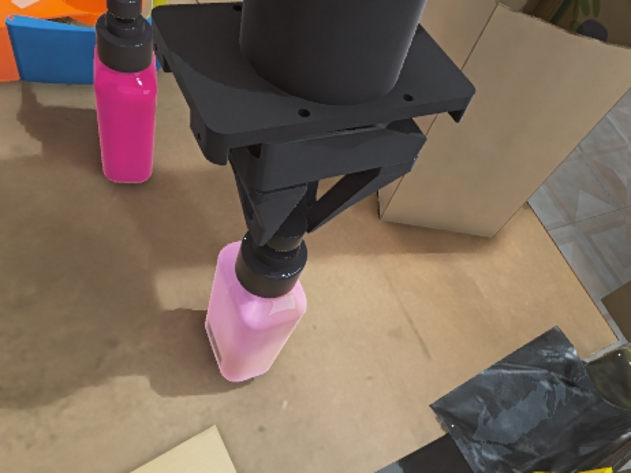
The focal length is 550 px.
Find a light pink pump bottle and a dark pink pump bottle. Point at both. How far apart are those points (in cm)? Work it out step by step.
Light pink pump bottle: at (232, 311), depth ≈ 30.4 cm
Dark pink pump bottle: at (114, 96), depth ≈ 36.6 cm
Offset in the image plane ≈ 16.4 cm
Depth offset = 36.6 - 30.4 = 6.2 cm
Distance = sqrt(offset in the image plane^2 + depth offset^2) = sqrt(16.4^2 + 6.2^2) = 17.5 cm
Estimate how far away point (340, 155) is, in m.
0.193
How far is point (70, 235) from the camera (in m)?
0.412
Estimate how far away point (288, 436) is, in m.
0.386
